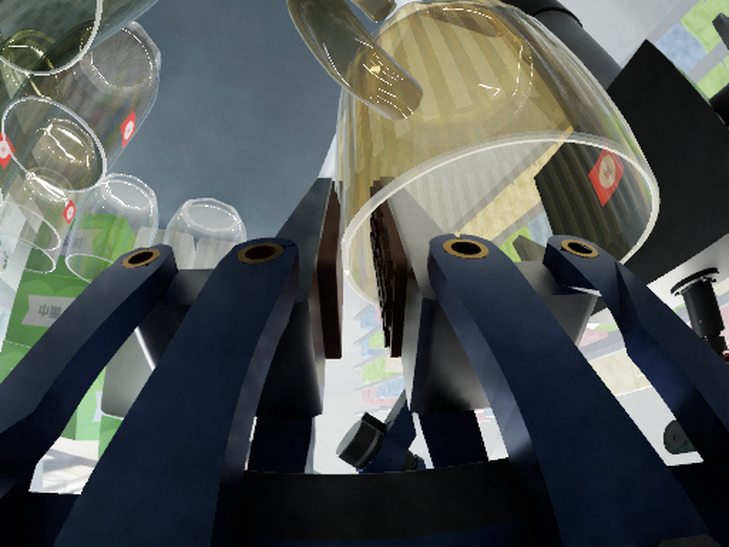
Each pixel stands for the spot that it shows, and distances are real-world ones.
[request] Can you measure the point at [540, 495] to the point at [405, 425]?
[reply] Roughly 0.551 m.
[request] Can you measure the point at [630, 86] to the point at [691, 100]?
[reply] Roughly 0.094 m.
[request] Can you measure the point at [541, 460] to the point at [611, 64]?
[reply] Roughly 0.601 m.
